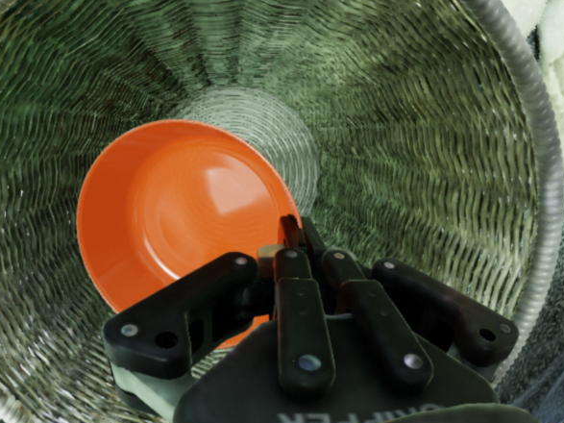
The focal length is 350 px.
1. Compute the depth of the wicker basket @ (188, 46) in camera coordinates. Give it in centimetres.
20.7 cm.
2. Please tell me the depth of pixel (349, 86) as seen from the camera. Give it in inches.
8.8 in.
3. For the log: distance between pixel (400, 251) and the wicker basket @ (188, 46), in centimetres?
19.4 cm.
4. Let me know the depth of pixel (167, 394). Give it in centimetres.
7.0 cm.
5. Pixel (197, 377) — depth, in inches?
8.6 in.
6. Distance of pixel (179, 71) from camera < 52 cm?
Yes.
